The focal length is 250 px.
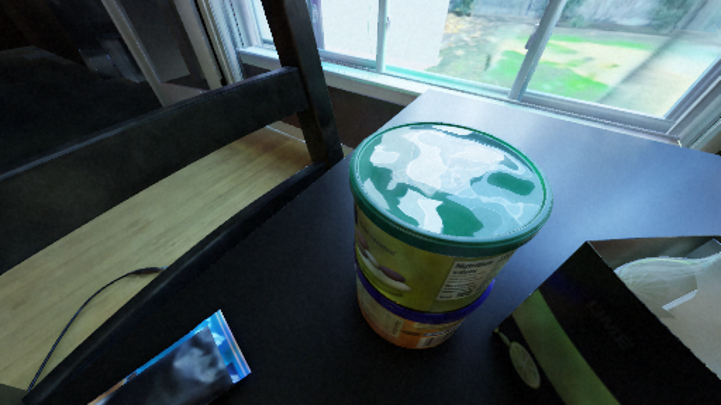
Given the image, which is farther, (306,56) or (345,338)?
(306,56)

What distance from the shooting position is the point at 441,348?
175 millimetres

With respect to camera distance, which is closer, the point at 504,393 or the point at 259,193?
the point at 504,393

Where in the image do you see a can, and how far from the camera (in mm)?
(449, 293), 111 mm

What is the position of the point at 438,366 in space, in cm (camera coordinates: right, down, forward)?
(5.3, 11.1, 16.7)

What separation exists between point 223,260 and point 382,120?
1182 mm

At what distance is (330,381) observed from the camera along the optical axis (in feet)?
0.53

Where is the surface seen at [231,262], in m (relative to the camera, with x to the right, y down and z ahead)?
(-0.116, 0.054, 0.223)

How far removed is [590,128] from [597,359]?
1.416 feet

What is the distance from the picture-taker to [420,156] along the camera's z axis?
0.392 ft

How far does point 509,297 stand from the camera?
0.20 meters

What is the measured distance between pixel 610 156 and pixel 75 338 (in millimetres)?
1515

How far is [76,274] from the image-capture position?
1020mm

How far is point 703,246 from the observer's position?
0.11 m

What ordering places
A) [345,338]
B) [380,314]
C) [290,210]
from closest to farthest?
[380,314]
[345,338]
[290,210]

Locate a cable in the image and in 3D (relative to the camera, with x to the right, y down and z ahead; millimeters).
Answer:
(141, 272), at (-894, 285, 1011)

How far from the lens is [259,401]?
0.15m

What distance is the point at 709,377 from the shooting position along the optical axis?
74 millimetres

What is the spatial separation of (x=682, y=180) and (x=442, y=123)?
1.258ft
